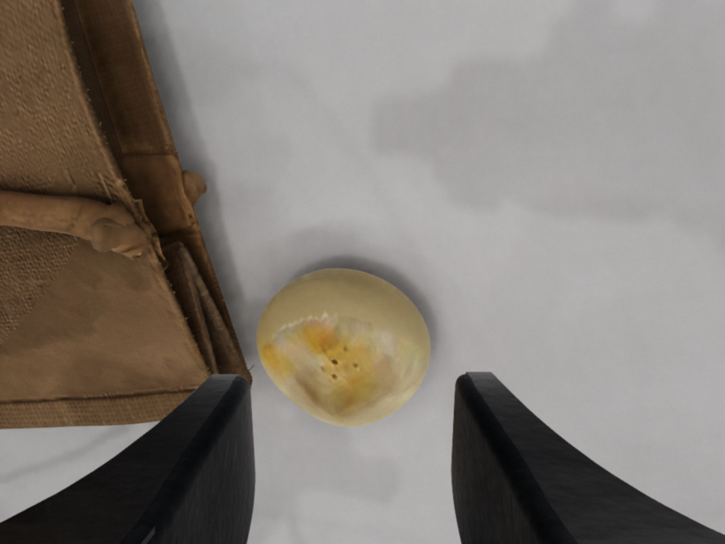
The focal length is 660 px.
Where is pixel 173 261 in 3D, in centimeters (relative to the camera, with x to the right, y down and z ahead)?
(-8.3, -0.5, 29.2)

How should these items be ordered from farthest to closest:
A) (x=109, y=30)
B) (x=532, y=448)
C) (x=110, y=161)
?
(x=109, y=30), (x=110, y=161), (x=532, y=448)

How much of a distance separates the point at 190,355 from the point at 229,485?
0.211 m

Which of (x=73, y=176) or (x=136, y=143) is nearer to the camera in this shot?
(x=73, y=176)

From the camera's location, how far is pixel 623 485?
0.236ft

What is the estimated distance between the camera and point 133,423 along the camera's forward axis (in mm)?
318

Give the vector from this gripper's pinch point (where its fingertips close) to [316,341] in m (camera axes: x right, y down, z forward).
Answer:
(-0.018, 0.003, 0.163)

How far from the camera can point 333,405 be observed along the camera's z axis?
0.937 ft

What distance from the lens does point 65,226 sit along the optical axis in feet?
0.824

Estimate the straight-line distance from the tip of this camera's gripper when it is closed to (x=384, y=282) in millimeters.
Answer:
176

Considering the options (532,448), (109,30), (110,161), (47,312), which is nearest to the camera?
(532,448)

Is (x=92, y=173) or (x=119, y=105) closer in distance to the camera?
(x=92, y=173)

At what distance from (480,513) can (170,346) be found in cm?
22.8

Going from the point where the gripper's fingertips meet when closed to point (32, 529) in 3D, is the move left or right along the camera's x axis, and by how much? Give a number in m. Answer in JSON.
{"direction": "left", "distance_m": 0.029}

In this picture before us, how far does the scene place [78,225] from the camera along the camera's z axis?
24.9 cm

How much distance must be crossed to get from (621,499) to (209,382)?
0.063 metres

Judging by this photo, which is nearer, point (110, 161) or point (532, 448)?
point (532, 448)

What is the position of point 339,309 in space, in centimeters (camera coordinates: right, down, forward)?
(-1.0, 1.5, 27.4)

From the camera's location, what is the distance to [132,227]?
10.09 inches

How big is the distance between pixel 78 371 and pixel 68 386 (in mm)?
12

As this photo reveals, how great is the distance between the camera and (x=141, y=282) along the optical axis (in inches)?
11.02

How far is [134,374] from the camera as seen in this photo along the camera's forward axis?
0.308 metres

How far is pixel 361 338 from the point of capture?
0.273 meters

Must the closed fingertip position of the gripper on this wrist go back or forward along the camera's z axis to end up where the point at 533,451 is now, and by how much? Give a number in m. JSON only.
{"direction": "back", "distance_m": 0.033}

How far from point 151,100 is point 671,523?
264mm

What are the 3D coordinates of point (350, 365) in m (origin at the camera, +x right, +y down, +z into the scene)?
(-0.005, 0.039, 0.277)

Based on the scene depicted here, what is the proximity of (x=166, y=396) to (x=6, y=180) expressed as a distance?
116mm
